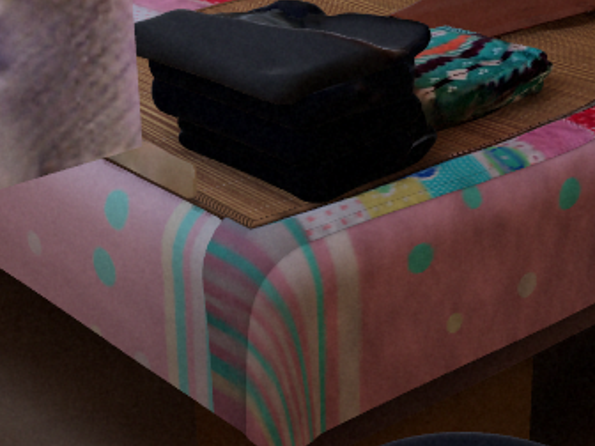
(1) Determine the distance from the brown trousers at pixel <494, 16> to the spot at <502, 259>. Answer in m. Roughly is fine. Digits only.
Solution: 0.6
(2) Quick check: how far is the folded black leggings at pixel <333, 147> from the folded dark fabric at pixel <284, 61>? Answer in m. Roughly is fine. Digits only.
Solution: 0.1
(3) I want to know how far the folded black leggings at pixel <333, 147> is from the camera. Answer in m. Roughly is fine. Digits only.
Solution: 1.7
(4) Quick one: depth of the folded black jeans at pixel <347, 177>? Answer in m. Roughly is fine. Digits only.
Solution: 1.7
